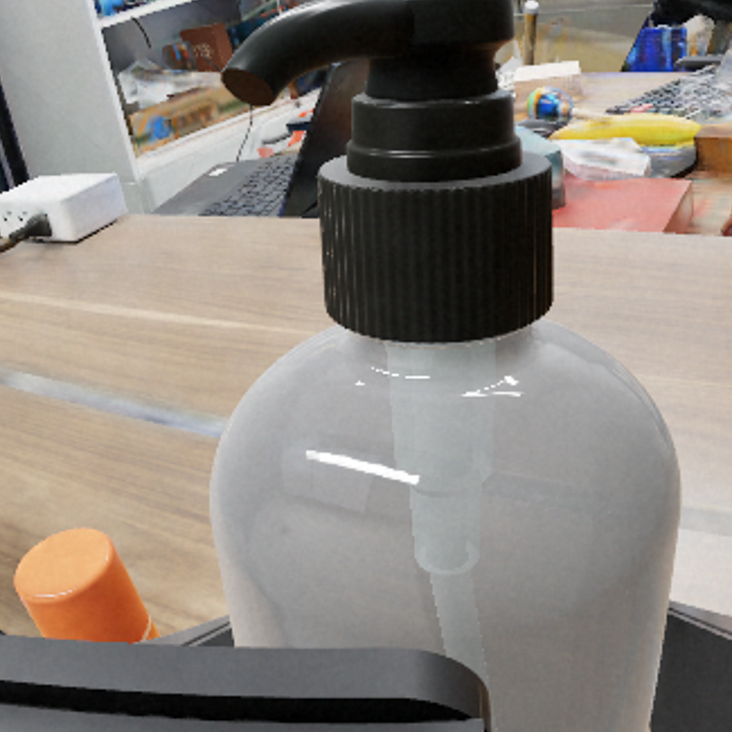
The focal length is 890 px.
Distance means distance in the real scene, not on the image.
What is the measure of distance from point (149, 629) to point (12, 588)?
0.614 feet

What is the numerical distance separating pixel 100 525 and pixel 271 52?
0.356 metres

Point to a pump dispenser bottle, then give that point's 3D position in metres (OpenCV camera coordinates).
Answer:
[561,503], at (0.022, 0.016, 0.100)

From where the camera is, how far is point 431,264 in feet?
0.333

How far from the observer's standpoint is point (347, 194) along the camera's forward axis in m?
0.103

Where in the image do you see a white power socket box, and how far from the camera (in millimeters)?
(57, 197), 787 millimeters

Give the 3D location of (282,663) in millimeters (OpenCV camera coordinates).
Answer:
(-4, 14, 41)

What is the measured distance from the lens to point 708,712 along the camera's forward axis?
0.111 metres

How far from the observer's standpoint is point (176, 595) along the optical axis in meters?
0.346

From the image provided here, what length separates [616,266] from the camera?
51.9cm

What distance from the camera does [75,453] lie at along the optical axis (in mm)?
462

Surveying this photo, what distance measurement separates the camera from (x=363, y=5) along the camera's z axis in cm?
8.8

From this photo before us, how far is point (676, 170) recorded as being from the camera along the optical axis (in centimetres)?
81.5

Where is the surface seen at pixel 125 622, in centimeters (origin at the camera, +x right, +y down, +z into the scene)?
(-5.9, 6.3, 20.6)
